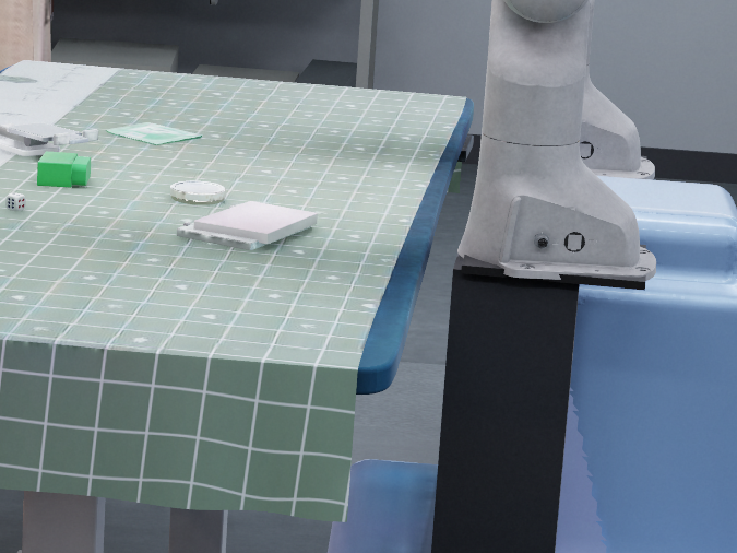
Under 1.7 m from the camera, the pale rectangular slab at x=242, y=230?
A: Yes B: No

B: No

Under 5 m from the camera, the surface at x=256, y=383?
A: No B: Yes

B: Yes

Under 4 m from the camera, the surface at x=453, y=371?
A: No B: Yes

B: Yes

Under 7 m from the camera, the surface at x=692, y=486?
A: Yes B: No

A: Yes

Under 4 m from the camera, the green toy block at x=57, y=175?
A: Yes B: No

A: Yes

